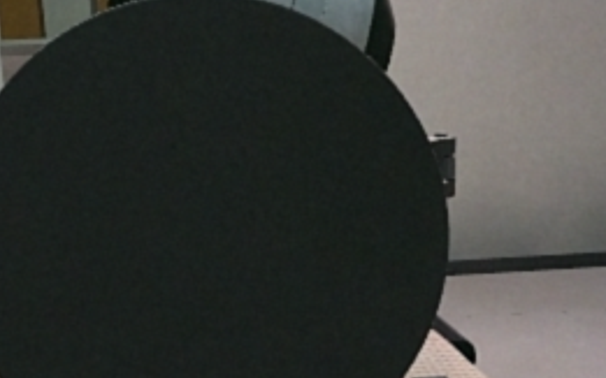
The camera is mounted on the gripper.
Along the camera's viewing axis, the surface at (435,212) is 4.6 inches out.
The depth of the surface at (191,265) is 4.4 inches.
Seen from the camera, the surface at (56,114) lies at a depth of 4.2 inches.
